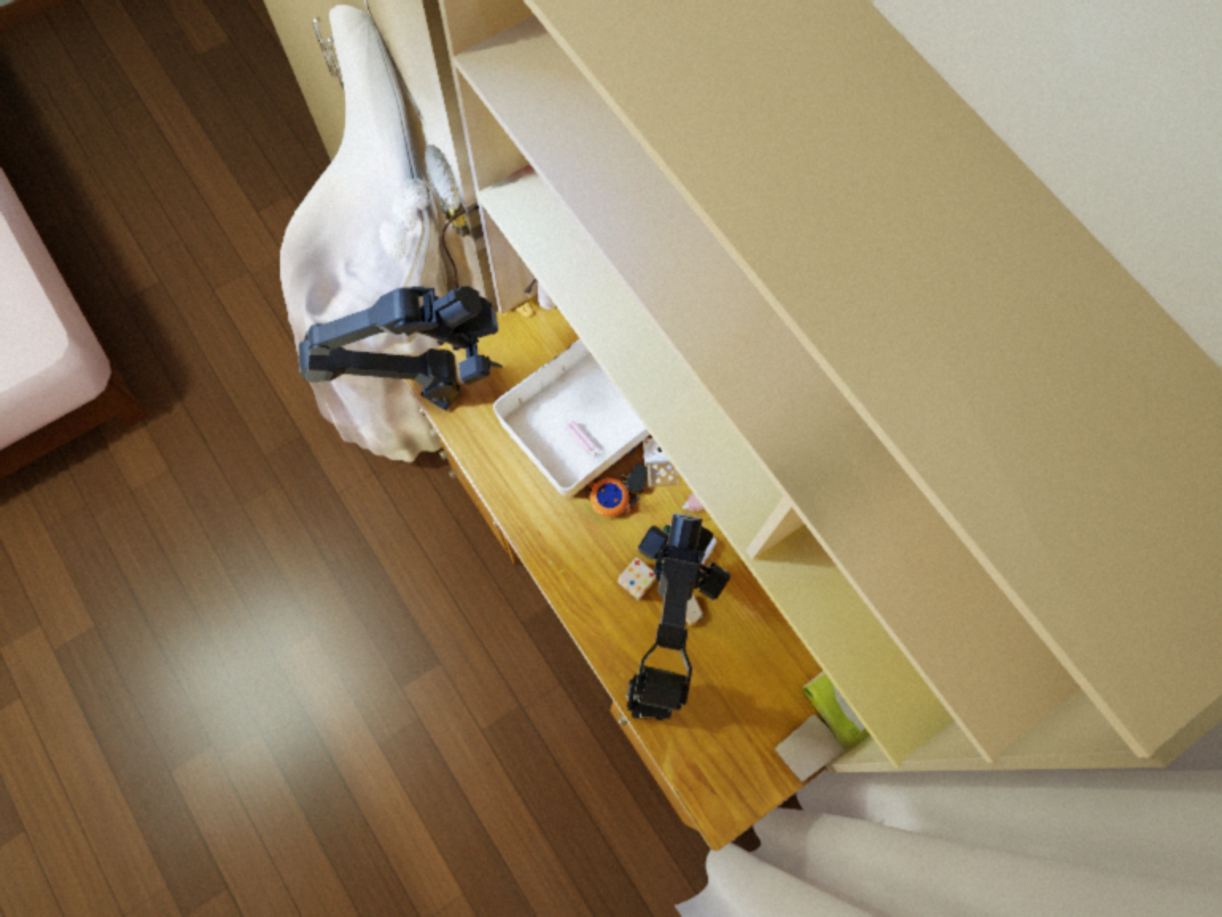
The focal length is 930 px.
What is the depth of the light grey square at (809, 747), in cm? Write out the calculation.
Actual span: about 10.9 cm
Edges: (788, 765), (830, 730)
Span in pixels = sqrt((830 - 788)^2 + (765 - 730)^2) = 55 px
Distance from the camera = focal length * actual span / span in pixels = 930 * 10.9 / 55 = 184.3 cm
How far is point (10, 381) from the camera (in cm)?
234.3
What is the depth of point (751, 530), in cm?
148.6
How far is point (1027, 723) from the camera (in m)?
1.074
